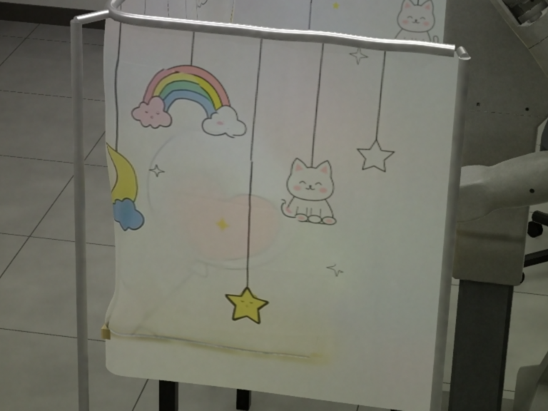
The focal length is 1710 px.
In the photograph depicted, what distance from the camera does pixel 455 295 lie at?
5330 mm

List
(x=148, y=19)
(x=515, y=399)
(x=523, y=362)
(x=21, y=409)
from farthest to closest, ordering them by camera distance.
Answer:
(x=523, y=362) → (x=21, y=409) → (x=515, y=399) → (x=148, y=19)

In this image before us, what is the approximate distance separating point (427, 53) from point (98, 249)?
2.547m

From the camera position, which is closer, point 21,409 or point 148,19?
point 148,19

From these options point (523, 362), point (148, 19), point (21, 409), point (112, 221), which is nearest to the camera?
point (148, 19)

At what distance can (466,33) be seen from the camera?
359.2 centimetres

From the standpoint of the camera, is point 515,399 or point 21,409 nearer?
point 515,399

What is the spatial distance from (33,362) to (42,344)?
107 millimetres

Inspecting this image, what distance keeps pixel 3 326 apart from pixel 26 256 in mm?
454

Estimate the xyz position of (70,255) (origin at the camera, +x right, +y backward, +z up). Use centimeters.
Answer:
(-65.4, -549.5, -16.2)

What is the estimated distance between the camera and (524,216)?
3743 mm

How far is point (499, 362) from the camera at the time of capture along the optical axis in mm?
3943

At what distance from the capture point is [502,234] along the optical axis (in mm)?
3771

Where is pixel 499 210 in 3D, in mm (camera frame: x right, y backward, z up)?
(496, -3748, -12)

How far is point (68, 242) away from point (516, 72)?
2.331 metres

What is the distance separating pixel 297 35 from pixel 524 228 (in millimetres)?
834

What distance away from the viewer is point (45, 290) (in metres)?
5.278

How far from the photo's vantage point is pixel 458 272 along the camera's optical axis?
12.606 feet

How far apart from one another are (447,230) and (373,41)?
39.6cm

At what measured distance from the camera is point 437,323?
3.375 m

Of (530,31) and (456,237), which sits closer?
(530,31)

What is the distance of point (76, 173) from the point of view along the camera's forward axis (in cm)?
337.9

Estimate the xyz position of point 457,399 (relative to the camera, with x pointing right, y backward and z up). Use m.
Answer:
(0.429, -4.005, -0.454)
